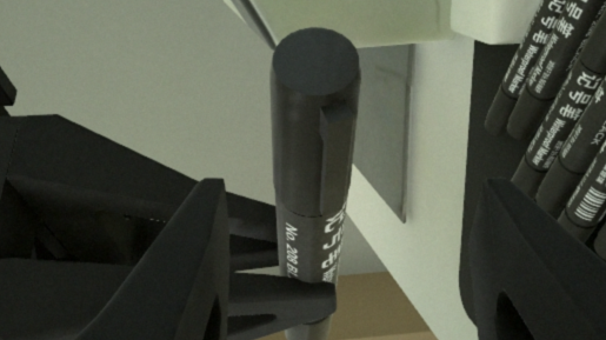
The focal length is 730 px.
How far back from the lens is the black marker at (307, 79) in centimeters? Use a full sentence.
The picture puts the black marker at (307, 79) at a depth of 11.0 cm.

What's the as-the-crow-flies distance from the point at (599, 287) to the point at (37, 118) in centimeters? Use a full sentence.
The distance from the point at (599, 287) to the point at (37, 118) is 14.1 cm.

the depth at the point at (86, 275) in centimeters? Use a full sentence.
From where the picture was taken, the point at (86, 275) is about 15.8 cm away.

which is nearer, the point at (292, 197) or the point at (599, 287)
Use a full sentence.
Comparing the point at (292, 197) and the point at (599, 287), the smaller distance from the camera belongs to the point at (599, 287).

What's the depth to the point at (547, 267) in centimeters? Use a full sentence.
From the lens, the point at (547, 267) is about 7.3 cm away.

